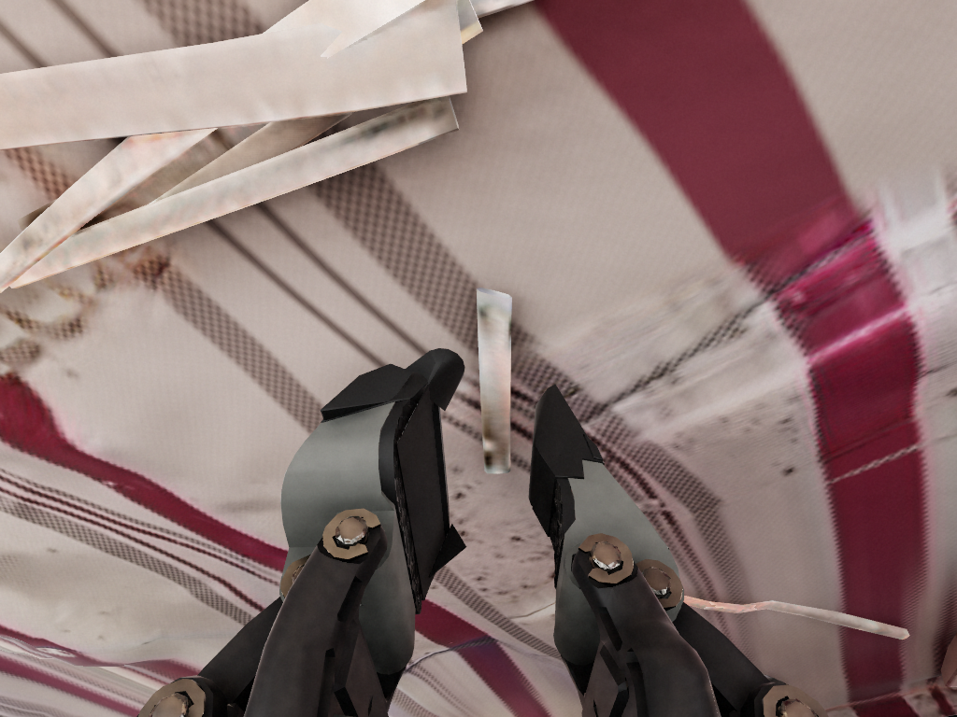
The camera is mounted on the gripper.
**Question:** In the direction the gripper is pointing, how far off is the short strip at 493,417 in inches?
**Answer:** 0.3 inches.

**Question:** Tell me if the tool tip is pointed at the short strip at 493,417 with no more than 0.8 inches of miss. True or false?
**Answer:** True.

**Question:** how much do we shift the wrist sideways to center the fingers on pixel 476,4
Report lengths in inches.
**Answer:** 0.2 inches left.

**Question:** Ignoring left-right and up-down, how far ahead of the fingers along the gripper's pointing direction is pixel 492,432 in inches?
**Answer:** 0.3 inches.

